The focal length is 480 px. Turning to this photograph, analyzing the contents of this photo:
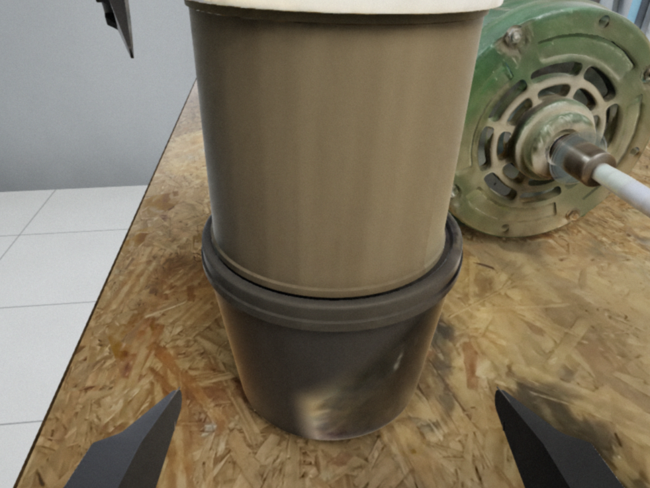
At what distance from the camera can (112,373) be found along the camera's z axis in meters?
0.27

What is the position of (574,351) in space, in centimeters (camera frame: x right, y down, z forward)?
(14.9, 6.4, 28.5)

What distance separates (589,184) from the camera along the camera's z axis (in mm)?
290

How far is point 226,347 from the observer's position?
11.28 inches

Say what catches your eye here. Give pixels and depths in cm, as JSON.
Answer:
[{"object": "motor shaft", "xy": [573, 152], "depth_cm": 29.5}]

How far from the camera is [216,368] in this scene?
273 millimetres

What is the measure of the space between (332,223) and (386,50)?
0.185ft

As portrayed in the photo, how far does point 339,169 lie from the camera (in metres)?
0.15

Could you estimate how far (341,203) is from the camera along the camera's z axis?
15.7 centimetres

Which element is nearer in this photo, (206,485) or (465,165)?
(206,485)

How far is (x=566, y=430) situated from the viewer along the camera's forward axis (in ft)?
0.79

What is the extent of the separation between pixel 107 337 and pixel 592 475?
10.59 inches

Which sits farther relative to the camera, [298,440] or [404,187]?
[298,440]

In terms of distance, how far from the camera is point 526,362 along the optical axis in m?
0.28

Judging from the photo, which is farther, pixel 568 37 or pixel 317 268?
pixel 568 37

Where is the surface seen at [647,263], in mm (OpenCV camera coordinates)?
(244, 15, 361)

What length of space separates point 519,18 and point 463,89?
180mm

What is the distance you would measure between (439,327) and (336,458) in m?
0.11
